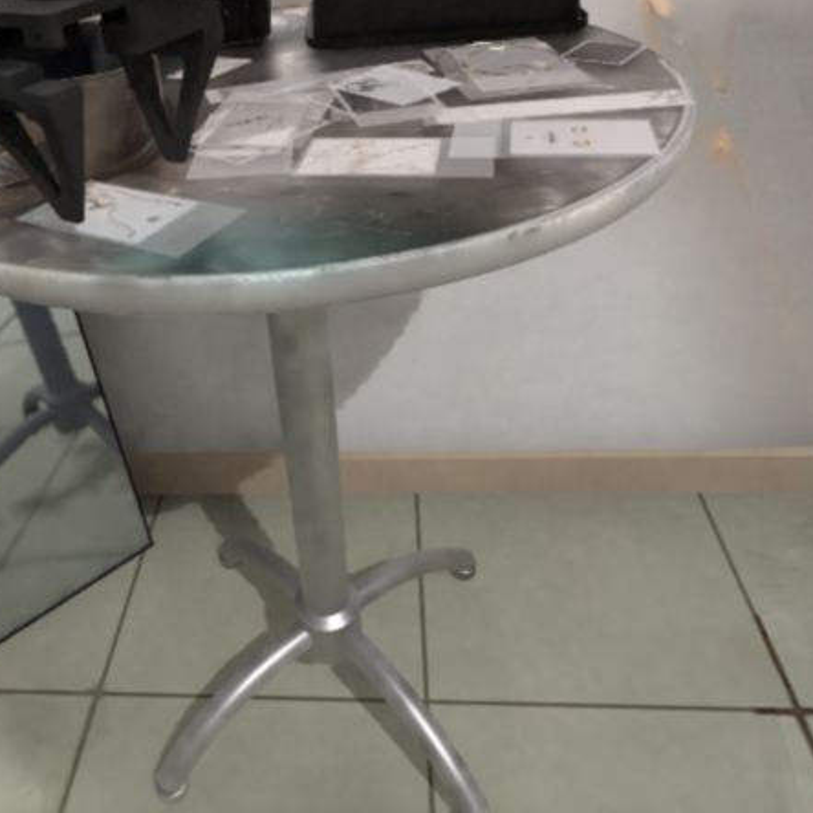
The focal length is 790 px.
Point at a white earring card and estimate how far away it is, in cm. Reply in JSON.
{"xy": [524, 132], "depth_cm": 49.1}
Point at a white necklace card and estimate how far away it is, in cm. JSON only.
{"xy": [108, 216], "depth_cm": 43.7}
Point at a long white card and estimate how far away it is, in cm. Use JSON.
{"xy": [493, 110], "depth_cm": 52.8}
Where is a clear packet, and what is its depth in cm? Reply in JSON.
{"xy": [491, 74], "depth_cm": 57.5}
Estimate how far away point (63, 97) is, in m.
0.34
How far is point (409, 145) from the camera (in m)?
0.49
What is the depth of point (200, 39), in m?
0.40
